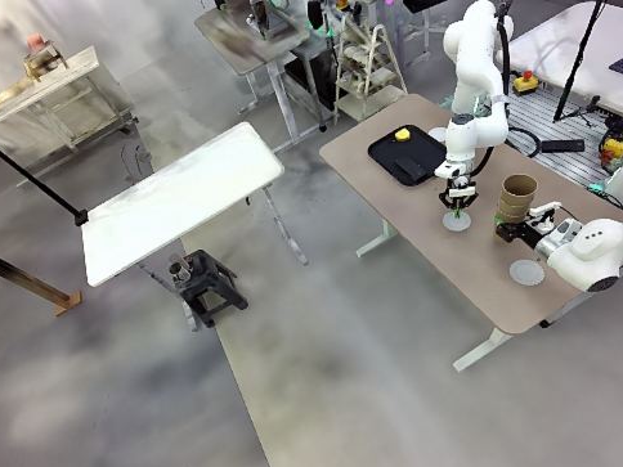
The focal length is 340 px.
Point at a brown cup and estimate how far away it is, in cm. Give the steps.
Location: (524, 189)
Opposite edges: (502, 189), (536, 189)
Size in the image = 536 − 502 = 34 px
True size ≈ 10.2 cm
Depth = focal length × true size ÷ size in the image = 340 × 10.2 ÷ 34 = 102.0 cm
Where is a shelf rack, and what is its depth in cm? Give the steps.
Location: (371, 104)
Opposite edges: (334, 82), (396, 60)
Size in the image = √((396 − 334)² + (82 − 60)²) = 66 px
True size ≈ 52.8 cm
Depth = focal length × true size ÷ size in the image = 340 × 52.8 ÷ 66 = 272.0 cm
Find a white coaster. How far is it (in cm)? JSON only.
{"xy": [533, 275], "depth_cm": 111.9}
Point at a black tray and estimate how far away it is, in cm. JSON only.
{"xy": [431, 149], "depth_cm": 152.7}
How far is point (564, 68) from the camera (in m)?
1.680
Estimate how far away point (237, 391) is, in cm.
212.4
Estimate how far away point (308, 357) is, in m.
2.116
